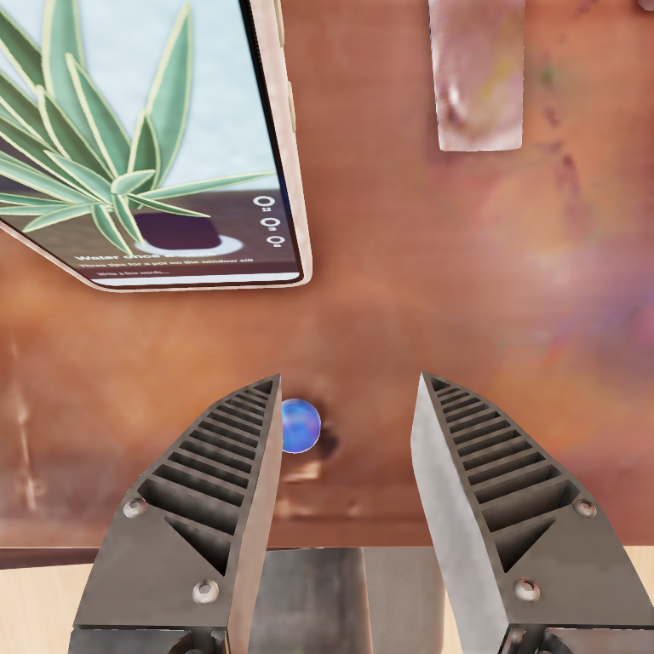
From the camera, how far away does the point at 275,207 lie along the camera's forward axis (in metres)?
0.125

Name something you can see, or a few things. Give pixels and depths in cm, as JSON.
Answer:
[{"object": "small flat rectangle", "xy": [460, 46], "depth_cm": 16.9}]

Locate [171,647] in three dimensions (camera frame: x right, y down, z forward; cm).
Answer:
(-2.1, 4.4, 7.1)

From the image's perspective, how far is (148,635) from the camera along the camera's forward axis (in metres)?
0.072

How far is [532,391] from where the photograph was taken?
0.648 ft

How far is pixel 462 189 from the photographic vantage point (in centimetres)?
18.2

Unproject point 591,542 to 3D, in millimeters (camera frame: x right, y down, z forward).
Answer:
(44, 36, 84)

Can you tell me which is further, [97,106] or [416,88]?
[416,88]

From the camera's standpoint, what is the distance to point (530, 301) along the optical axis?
190 millimetres

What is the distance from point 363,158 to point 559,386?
0.114 metres

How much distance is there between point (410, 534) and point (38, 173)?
18.4 cm

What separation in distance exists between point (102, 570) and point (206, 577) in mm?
16

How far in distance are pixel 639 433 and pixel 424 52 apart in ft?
0.539

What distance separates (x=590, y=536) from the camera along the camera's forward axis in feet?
0.280

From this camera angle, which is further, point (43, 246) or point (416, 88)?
point (416, 88)

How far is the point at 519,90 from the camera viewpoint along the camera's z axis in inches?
6.78

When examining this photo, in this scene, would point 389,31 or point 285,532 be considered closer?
point 389,31

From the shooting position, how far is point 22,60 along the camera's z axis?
76 millimetres
